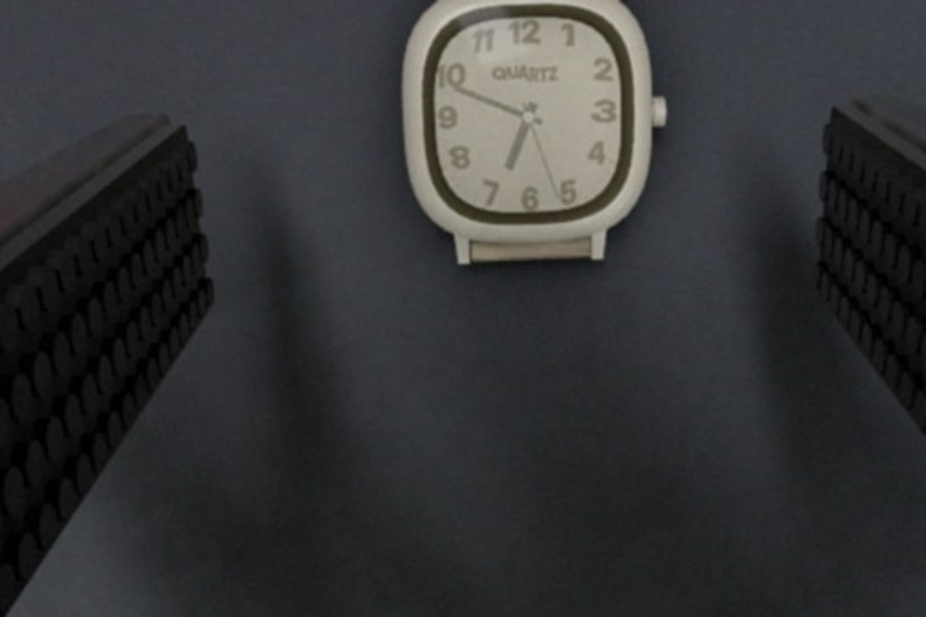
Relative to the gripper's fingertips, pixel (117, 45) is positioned 0.058 m left, 0.009 m up and 0.057 m forward.
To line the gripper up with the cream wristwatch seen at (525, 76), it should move 0.002 m right and 0.008 m up.
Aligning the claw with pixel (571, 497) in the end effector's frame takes 0.010 m right and 0.054 m down.
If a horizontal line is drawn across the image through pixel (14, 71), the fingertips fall below it.
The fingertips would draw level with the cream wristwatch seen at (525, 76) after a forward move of 0.037 m.
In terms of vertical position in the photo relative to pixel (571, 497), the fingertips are further up.
